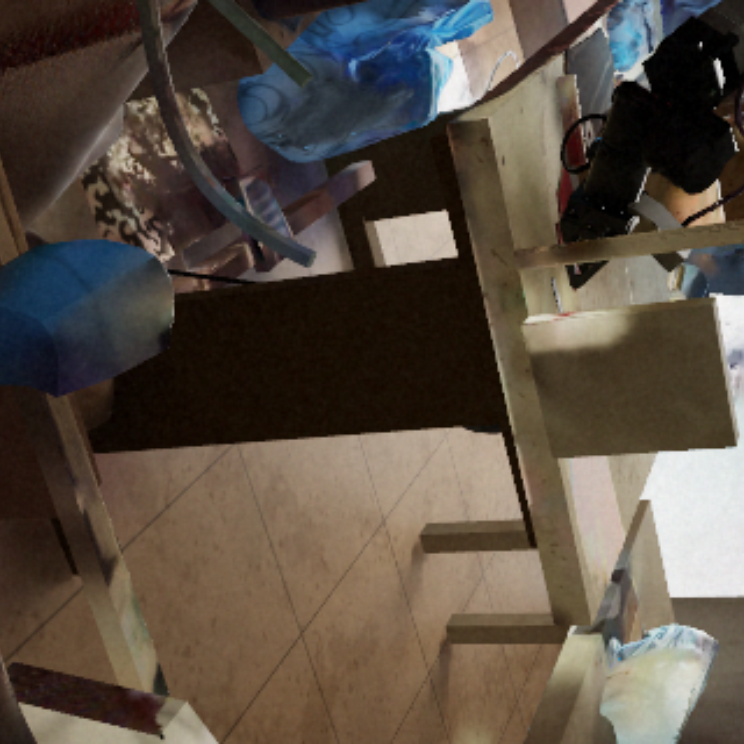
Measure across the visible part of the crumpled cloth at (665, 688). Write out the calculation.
Physical size ~ 17.7 cm
Opposite edges: (609, 667), (697, 701)
Size in the image = sqrt((697 - 609)**2 + (701 - 667)**2) = 94 px
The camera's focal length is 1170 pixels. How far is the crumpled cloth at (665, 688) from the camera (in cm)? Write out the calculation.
Distance = focal length * physical size / size in the image = 1170 * 17.7 / 94 = 220.3 cm
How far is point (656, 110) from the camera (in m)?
1.114
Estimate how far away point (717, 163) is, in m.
1.105
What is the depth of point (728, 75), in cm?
116.5
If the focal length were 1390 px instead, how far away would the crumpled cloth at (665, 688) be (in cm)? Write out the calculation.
Distance = focal length * physical size / size in the image = 1390 * 17.7 / 94 = 261.7 cm
